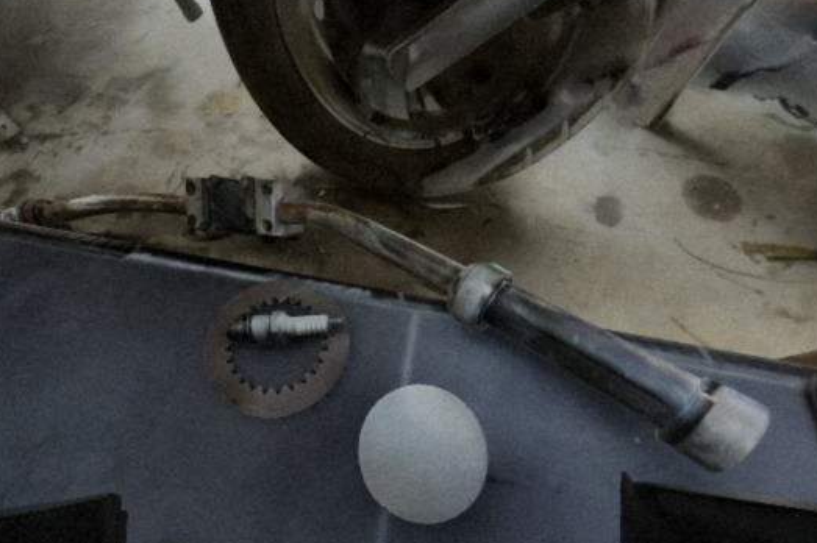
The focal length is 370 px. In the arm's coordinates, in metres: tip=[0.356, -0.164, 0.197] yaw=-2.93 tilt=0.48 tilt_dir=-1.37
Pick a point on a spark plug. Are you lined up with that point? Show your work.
Spark plug: pixel (281, 333)
Where the gripper would land: (367, 504)
Offset right in the picture ≈ -0.054 m
Offset up in the picture ≈ 0.097 m
Picture right, in the arm's axes = (cos(yaw), sin(yaw)) = (cos(-2.93), sin(-2.93)) = (-0.978, -0.210)
Picture up, in the arm's axes = (-sin(yaw), cos(yaw)) = (0.210, -0.978)
Move = offset right * picture right + offset up * picture up = -0.054 * (-0.978, -0.210) + 0.097 * (0.210, -0.978) = (0.073, -0.084) m
New position = tip + move = (0.356, -0.164) + (0.073, -0.084) = (0.429, -0.248) m
Distance to move = sqrt(0.073^2 + (-0.084)^2) = 0.111 m
Lined up (within 0.02 m)? 0.111 >= 0.02, so no
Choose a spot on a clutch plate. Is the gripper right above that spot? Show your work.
Clutch plate: pixel (250, 403)
Where the gripper would land: (367, 504)
Offset right in the picture ≈ -0.073 m
Offset up in the picture ≈ 0.057 m
Picture right, in the arm's axes = (cos(yaw), sin(yaw)) = (cos(-2.93), sin(-2.93)) = (-0.978, -0.210)
Picture up, in the arm's axes = (-sin(yaw), cos(yaw)) = (0.210, -0.978)
Move = offset right * picture right + offset up * picture up = -0.073 * (-0.978, -0.210) + 0.057 * (0.210, -0.978) = (0.083, -0.040) m
New position = tip + move = (0.356, -0.164) + (0.083, -0.040) = (0.439, -0.204) m
Distance to move = sqrt(0.083^2 + (-0.040)^2) = 0.092 m
Lined up (within 0.02 m)? 0.092 >= 0.02, so no
